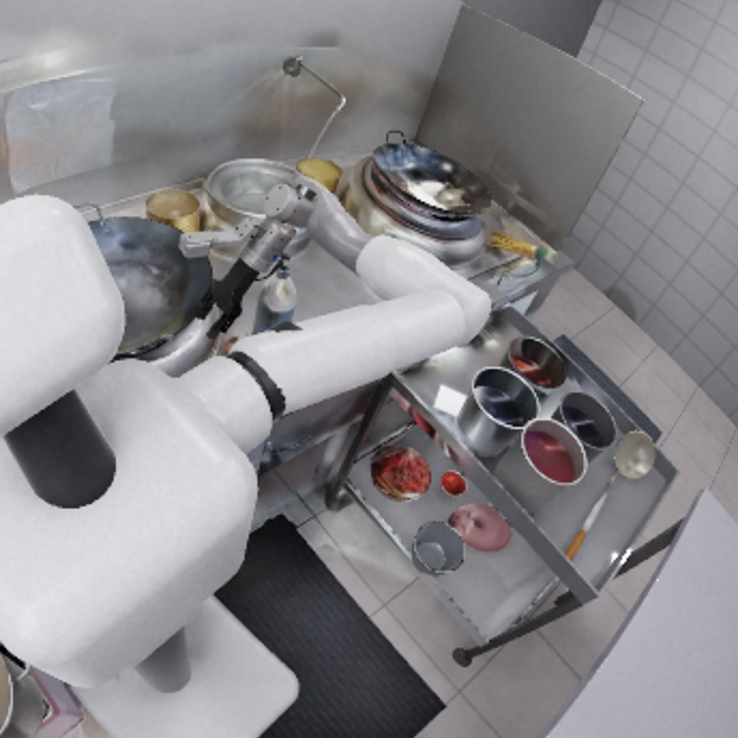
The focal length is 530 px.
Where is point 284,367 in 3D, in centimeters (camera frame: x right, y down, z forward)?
(-8.3, -0.1, 51.0)

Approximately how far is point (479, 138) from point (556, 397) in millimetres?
1165

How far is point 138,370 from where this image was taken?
43.0 cm

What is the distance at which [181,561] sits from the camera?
0.359m

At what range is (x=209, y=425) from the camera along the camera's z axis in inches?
16.68

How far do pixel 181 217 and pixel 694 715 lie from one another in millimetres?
1769

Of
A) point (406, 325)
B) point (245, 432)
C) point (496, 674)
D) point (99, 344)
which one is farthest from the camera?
point (496, 674)

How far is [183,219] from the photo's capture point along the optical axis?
4.449ft

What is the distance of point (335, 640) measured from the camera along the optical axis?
1.522 meters

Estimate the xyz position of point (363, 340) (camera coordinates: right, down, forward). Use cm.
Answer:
(-0.6, -3.1, 56.8)

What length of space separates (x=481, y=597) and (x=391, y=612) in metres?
0.316

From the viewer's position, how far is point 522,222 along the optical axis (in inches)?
80.09

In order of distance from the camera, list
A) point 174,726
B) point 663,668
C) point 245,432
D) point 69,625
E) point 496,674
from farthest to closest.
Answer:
point 496,674, point 174,726, point 663,668, point 245,432, point 69,625

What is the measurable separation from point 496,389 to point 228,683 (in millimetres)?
1018

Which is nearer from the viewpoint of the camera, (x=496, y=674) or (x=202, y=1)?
(x=202, y=1)

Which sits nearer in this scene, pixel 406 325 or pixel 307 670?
pixel 406 325

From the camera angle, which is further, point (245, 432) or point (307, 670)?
point (307, 670)

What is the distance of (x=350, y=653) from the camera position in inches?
59.30

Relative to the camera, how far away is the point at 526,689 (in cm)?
156.3

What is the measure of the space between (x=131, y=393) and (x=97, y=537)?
13.1 centimetres

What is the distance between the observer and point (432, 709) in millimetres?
1443

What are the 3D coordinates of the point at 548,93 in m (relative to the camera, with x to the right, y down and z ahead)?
(0.679, -1.029, 1.710)

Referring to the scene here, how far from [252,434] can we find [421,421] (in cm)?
82.6
